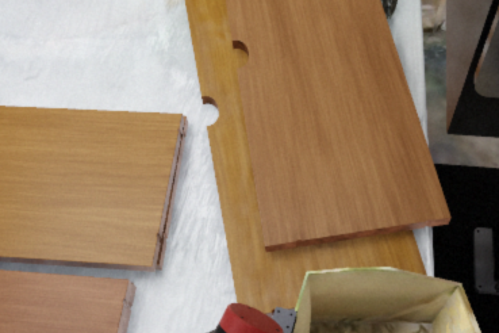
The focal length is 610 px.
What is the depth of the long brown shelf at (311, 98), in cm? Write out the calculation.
Real size ≈ 31.5 cm
Edge pixels: (243, 110), (407, 83)
Apparent size = √((407 - 243)² + (110 - 83)²) = 166 px
Depth = focal length · real size / apparent size = 610 · 31.5 / 166 = 115.8 cm
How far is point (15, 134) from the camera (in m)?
1.149
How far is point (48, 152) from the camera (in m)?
1.127
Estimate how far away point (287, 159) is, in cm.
109.6
